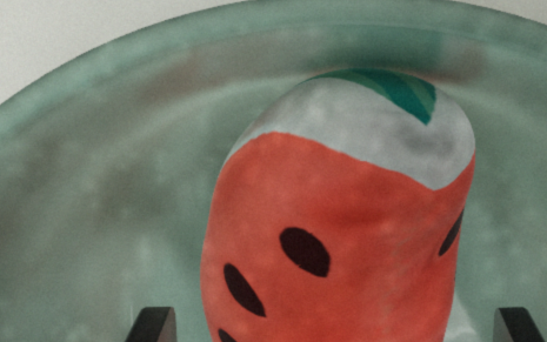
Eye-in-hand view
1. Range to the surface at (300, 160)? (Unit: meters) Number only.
0.123
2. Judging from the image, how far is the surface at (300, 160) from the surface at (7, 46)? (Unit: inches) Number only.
4.2
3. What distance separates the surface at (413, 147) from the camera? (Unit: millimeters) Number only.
111
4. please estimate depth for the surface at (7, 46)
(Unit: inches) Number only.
7.9
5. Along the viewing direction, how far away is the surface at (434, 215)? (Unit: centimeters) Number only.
12.4
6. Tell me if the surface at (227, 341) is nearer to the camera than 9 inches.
Yes.
